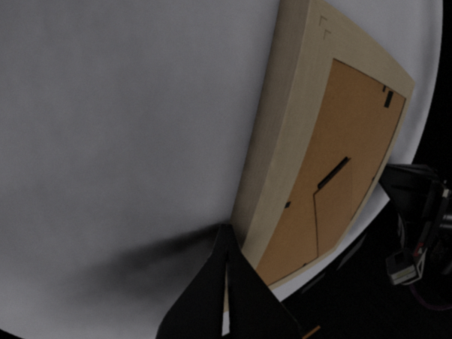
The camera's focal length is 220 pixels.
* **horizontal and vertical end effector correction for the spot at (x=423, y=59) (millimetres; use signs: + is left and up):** (-287, +164)
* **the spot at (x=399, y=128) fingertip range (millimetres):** 208
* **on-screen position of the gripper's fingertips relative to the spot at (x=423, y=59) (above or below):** below
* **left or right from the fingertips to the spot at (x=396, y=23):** right
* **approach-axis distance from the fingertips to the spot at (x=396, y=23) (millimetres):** 44
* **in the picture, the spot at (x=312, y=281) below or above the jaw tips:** below
